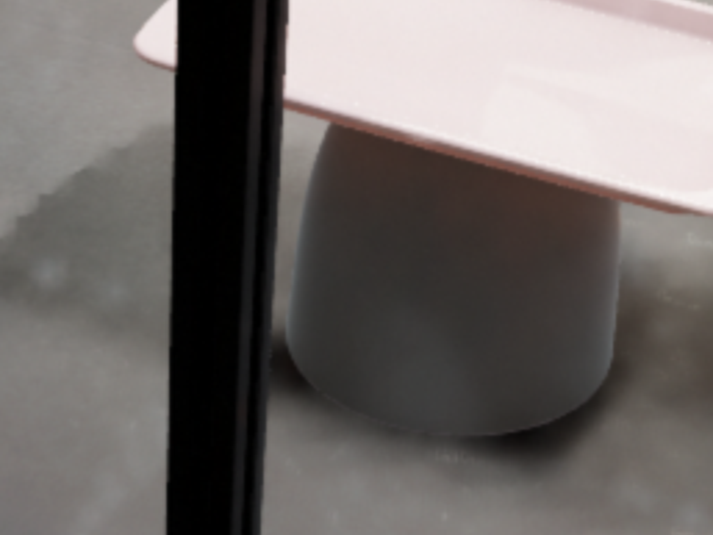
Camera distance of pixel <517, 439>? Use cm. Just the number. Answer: 67.2
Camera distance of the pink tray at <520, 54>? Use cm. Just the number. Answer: 67.7
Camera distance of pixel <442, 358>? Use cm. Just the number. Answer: 65.5
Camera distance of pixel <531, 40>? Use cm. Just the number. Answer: 68.8
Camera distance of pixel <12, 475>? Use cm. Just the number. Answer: 64.0
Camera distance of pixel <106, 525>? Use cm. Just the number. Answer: 62.2
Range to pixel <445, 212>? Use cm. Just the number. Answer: 63.5
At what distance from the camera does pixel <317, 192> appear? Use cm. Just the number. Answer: 67.1
